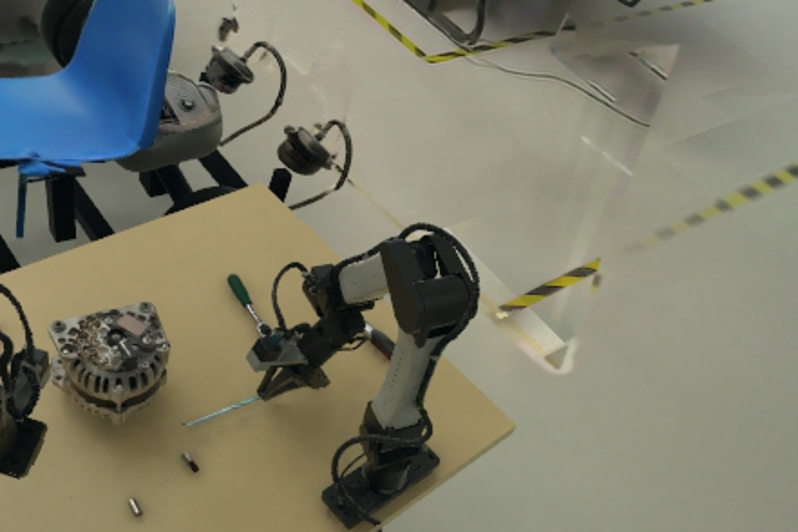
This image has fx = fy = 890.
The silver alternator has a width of 0.2 m.
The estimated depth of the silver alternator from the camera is 1.3 m.
